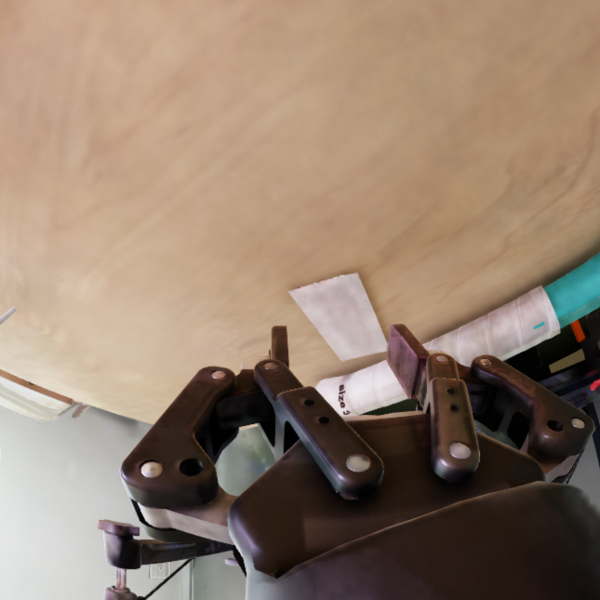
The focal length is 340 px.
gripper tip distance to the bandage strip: 21 mm
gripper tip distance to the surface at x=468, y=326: 96 mm
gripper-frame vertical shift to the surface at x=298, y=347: 28 mm down
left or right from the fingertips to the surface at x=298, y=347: Left
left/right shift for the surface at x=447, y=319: 79 mm to the right
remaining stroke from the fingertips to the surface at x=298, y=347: 47 mm
